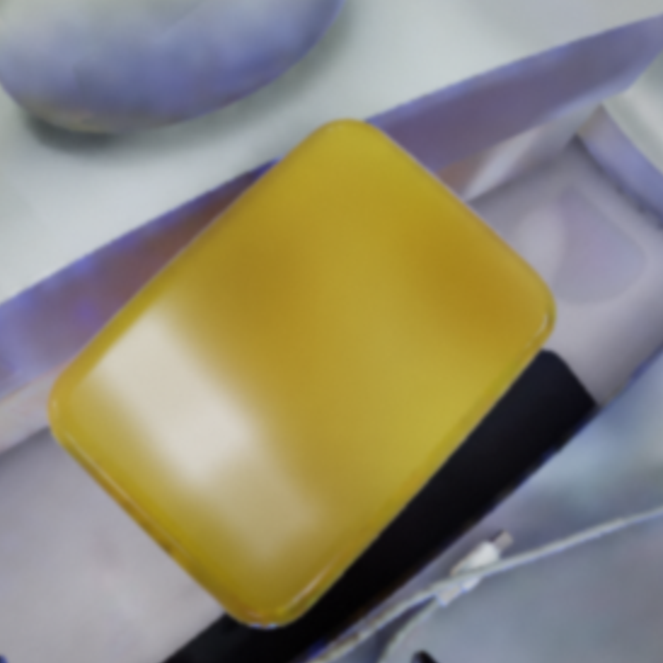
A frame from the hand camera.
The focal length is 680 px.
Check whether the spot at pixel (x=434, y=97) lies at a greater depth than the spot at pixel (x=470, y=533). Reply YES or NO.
NO
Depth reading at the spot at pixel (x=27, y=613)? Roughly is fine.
22 cm
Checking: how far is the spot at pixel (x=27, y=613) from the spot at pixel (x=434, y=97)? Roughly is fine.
22 cm
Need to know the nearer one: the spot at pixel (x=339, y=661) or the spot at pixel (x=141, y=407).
The spot at pixel (x=141, y=407)
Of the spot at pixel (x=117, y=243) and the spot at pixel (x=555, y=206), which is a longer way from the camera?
The spot at pixel (x=555, y=206)
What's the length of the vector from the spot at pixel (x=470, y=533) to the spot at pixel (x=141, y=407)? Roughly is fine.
15 cm
